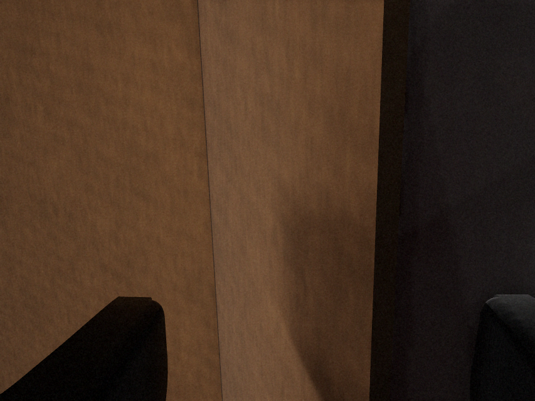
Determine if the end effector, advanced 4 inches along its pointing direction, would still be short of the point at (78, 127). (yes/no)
no
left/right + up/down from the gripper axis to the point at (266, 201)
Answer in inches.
Shift 0.3 inches to the left and 0.5 inches up.
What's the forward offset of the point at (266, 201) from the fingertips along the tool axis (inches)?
About 0.8 inches, forward only.
